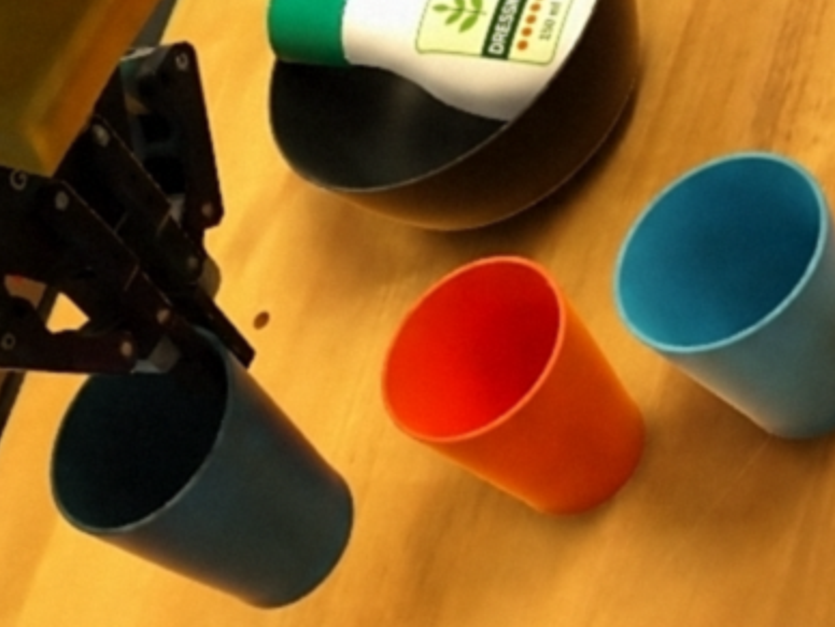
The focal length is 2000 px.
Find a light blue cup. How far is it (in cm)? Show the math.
Pixel: (700, 268)
Edges: (683, 174), (808, 437)
Size in pixels = √((808 - 683)² + (437 - 174)²) = 291 px
True size ≈ 10.4 cm
Distance from the camera = focal length · true size / size in pixels = 2000 · 10.4 / 291 = 71.5 cm
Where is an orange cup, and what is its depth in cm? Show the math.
Pixel: (543, 397)
Edges: (431, 286), (582, 512)
Size in pixels = √((582 - 431)² + (512 - 286)²) = 272 px
True size ≈ 10.4 cm
Distance from the camera = focal length · true size / size in pixels = 2000 · 10.4 / 272 = 76.5 cm
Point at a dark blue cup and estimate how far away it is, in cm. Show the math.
Pixel: (220, 509)
Edges: (125, 551), (281, 411)
Size in pixels = √((281 - 125)² + (551 - 411)²) = 210 px
True size ≈ 6.9 cm
Distance from the camera = focal length · true size / size in pixels = 2000 · 6.9 / 210 = 65.7 cm
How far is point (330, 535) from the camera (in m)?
0.68
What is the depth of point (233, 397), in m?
0.63
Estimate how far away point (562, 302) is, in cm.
71.0
